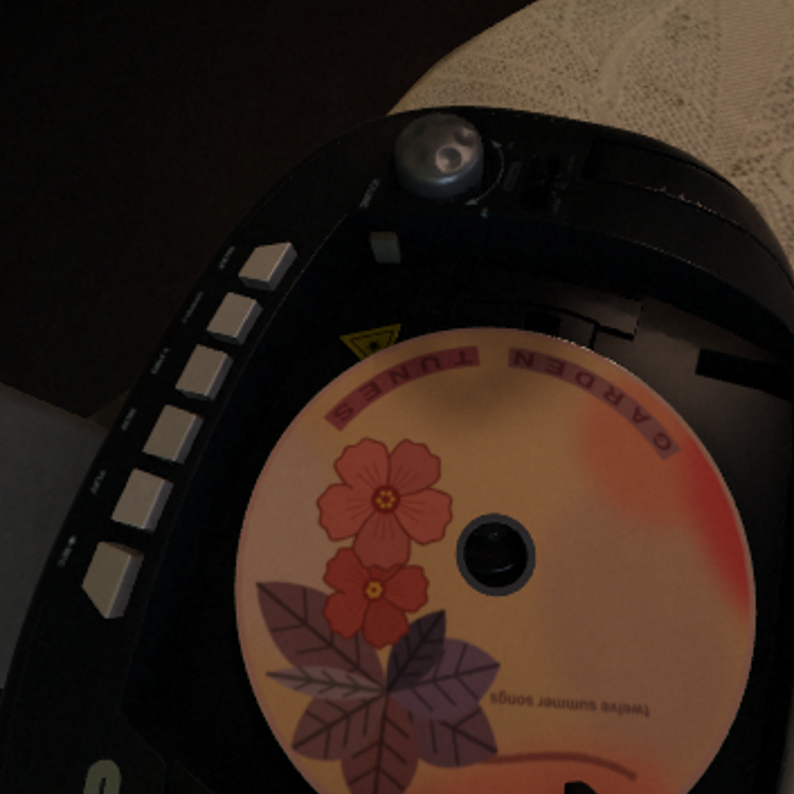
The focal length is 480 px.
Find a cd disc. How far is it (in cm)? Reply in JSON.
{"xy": [653, 547], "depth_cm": 11.3}
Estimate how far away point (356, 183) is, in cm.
14.1
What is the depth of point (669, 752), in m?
0.099
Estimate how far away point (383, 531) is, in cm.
11.3
